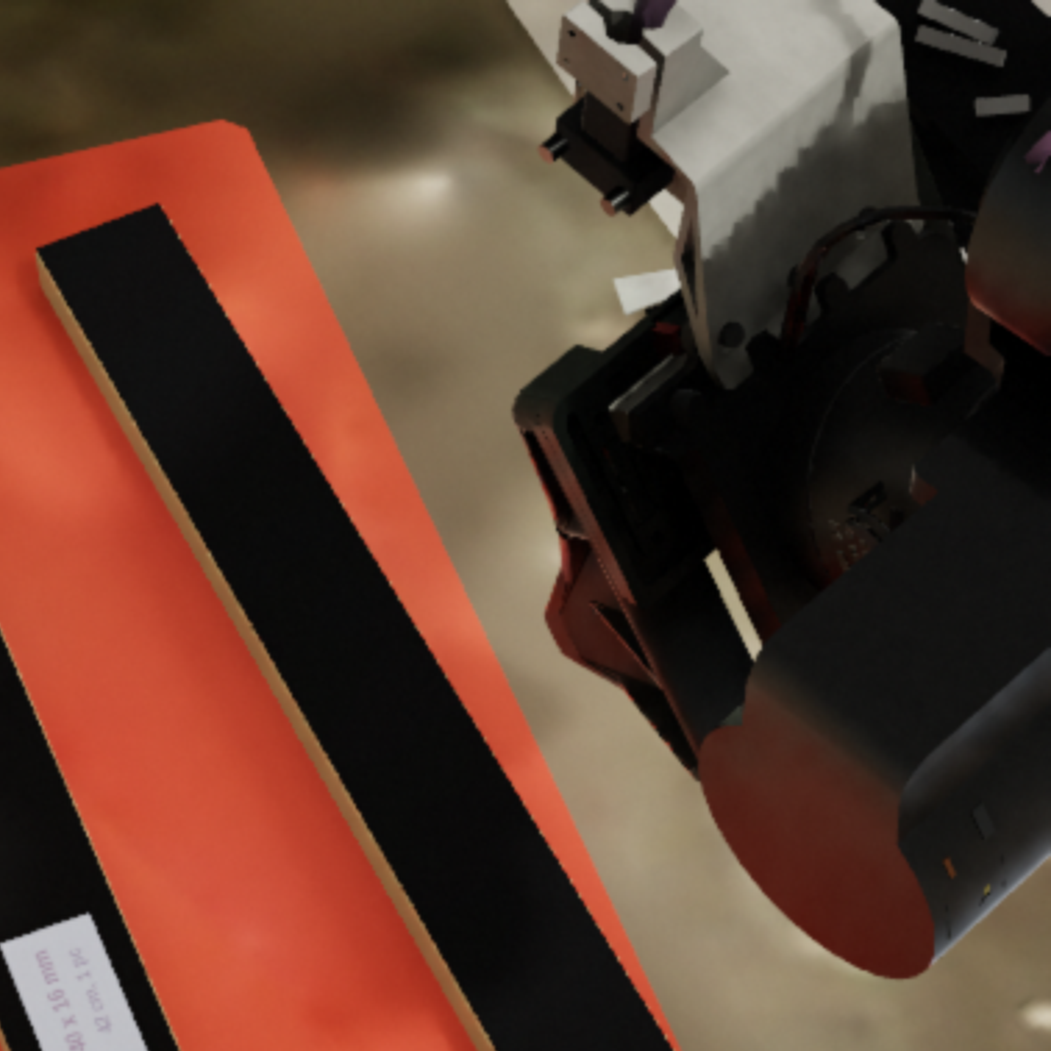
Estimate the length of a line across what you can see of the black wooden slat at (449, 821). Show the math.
True size ≈ 4.2 cm
Edge pixels: (372, 866), (514, 785)
Size in the image = √((514 − 372)² + (866 − 785)²) = 163 px
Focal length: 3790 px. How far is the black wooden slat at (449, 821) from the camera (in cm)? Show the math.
Distance from the camera = focal length × true size ÷ size in the image = 3790 × 4.2 ÷ 163 = 97.7 cm
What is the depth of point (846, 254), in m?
0.756
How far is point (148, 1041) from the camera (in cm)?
93.7
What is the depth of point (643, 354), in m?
0.755
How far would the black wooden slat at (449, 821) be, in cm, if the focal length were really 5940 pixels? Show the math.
Distance from the camera = focal length × true size ÷ size in the image = 5940 × 4.2 ÷ 163 = 153.1 cm
